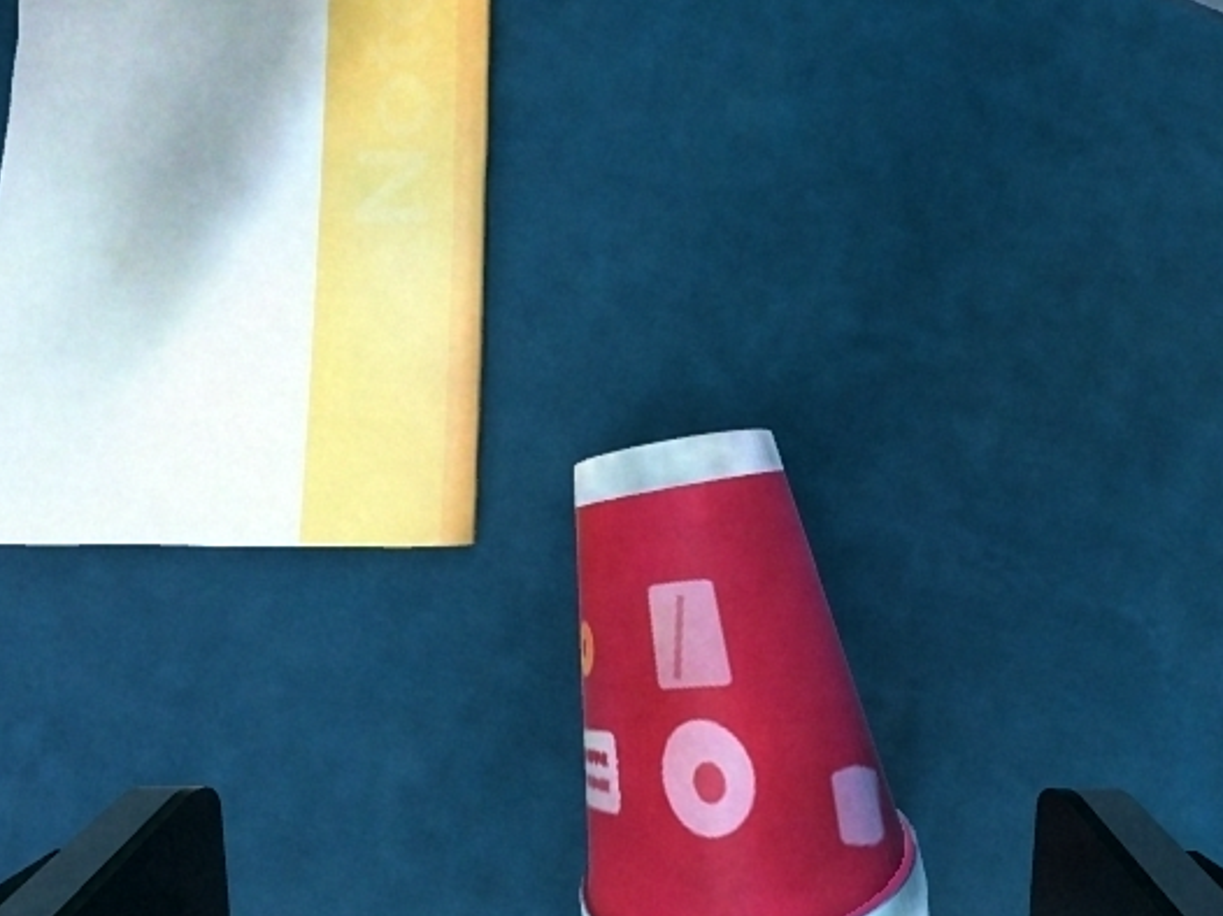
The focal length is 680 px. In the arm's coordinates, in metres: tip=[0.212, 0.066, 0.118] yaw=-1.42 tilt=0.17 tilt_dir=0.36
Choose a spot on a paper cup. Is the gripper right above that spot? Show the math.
Paper cup: pixel (738, 728)
Spot straight below the gripper: (654, 637)
Error right in the picture ≈ 0.017 m
Error up in the picture ≈ -0.016 m
Picture right, in the arm's axes = (cos(yaw), sin(yaw)) = (cos(-1.42), sin(-1.42)) = (0.150, -0.989)
Picture up, in the arm's axes = (-sin(yaw), cos(yaw)) = (0.989, 0.150)
Move = error right × picture right + error up × picture up = 0.017 × (0.150, -0.989) + (-0.016) × (0.989, 0.150) = (-0.013, -0.019) m
Target = tip + move = (0.212, 0.066) + (-0.013, -0.019) = (0.199, 0.047) m
Length of the move = √((-0.013)² + (-0.019)²) = 0.023 m
Lined up (within 0.02 m)? 0.023 ≥ 0.02, so no
